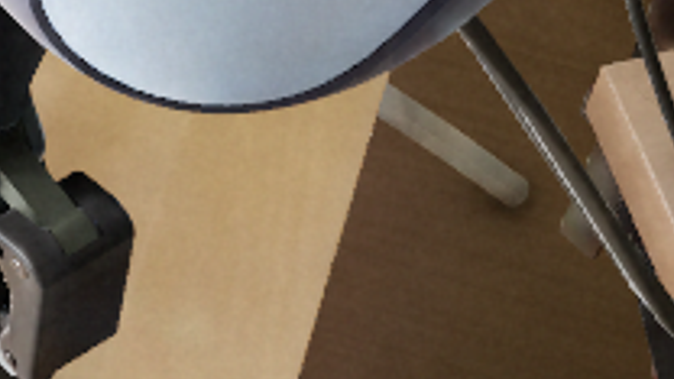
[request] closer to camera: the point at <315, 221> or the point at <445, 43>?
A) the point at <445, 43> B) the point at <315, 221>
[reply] B
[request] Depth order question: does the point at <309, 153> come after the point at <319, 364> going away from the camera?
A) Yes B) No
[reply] B
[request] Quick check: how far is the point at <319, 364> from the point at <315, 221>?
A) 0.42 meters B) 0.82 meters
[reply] B
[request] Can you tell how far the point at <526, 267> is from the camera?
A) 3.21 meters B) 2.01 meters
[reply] B
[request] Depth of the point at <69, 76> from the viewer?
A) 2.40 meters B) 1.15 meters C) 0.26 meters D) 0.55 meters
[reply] B
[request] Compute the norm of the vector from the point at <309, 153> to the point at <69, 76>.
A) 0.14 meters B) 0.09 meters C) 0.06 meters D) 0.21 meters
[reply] B
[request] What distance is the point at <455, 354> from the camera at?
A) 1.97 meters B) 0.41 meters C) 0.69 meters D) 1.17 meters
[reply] A
